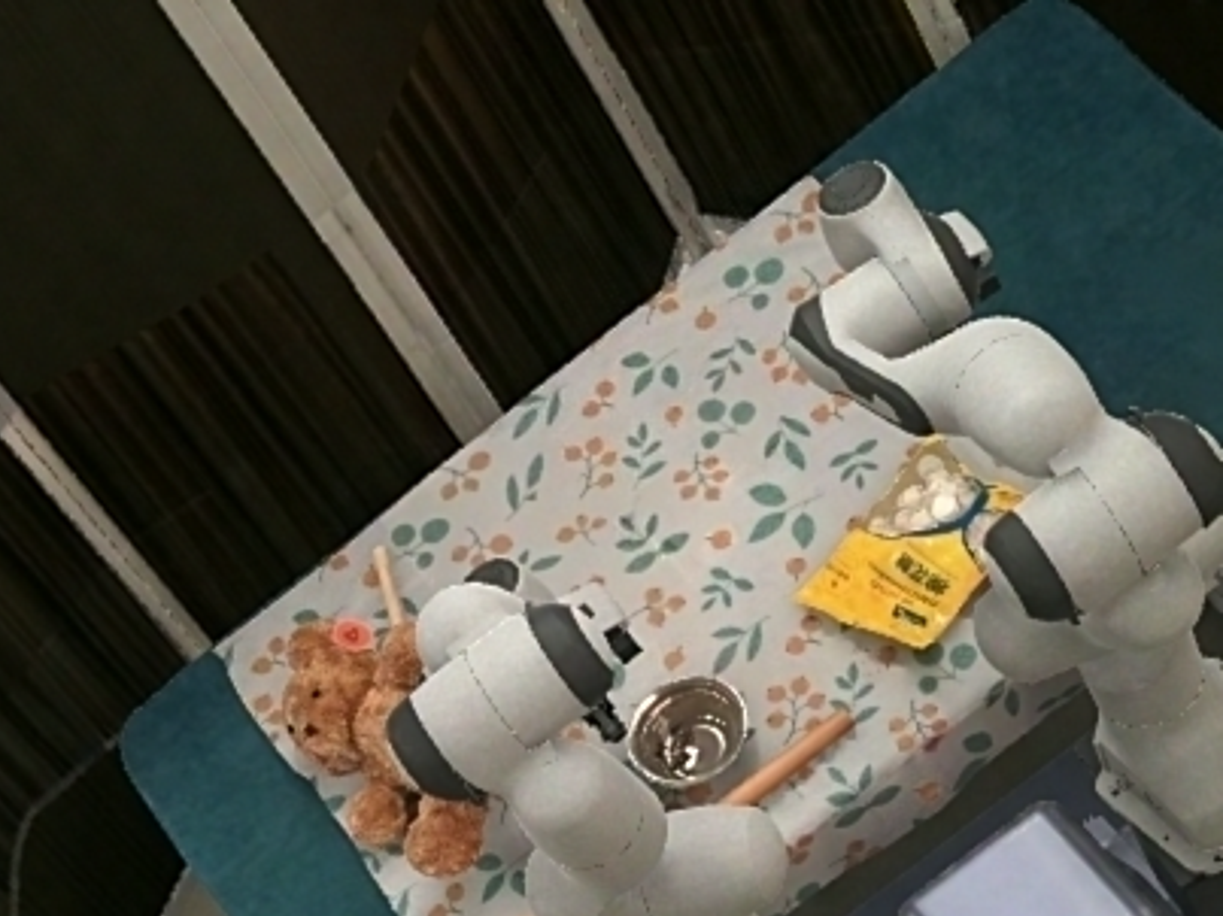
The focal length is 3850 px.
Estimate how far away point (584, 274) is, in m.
5.04
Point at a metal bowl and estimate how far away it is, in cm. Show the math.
Location: (650, 720)
Opposite edges: (642, 776), (731, 687)
Apparent span = √((731 - 642)² + (776 - 687)²) = 126 px
Real span ≈ 13.5 cm
Distance from the camera = focal length × real span / apparent span = 3850 × 13.5 / 126 = 412.5 cm
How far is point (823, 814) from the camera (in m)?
4.06
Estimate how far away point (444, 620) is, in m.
3.53
